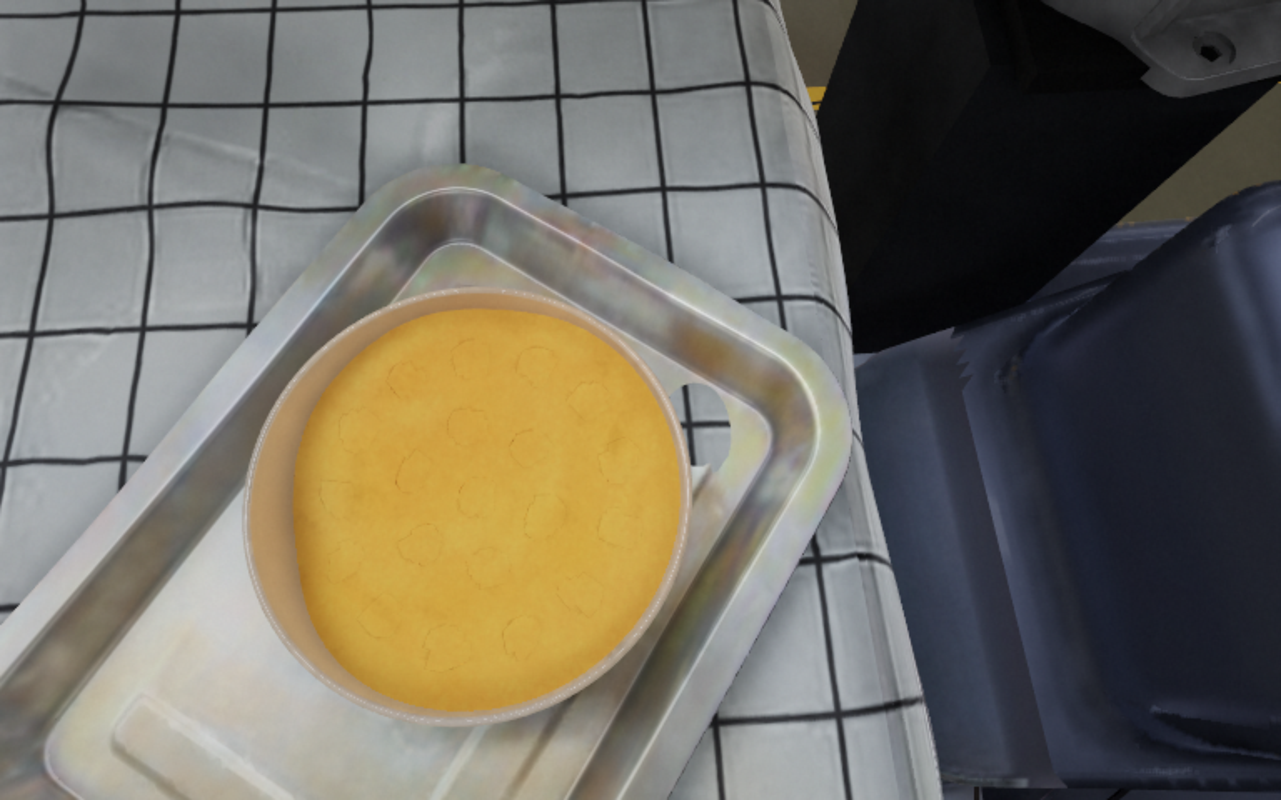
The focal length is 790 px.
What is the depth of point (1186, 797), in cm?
56.2
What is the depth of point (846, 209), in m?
0.513
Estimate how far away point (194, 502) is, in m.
0.245
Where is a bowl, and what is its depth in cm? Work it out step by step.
Location: (272, 580)
Edges: (467, 286), (467, 726)
Apparent size = 726 - 286 = 440 px
Actual size ≈ 11.5 cm
Distance from the camera = focal length × actual size / apparent size = 790 × 11.5 / 440 = 20.6 cm
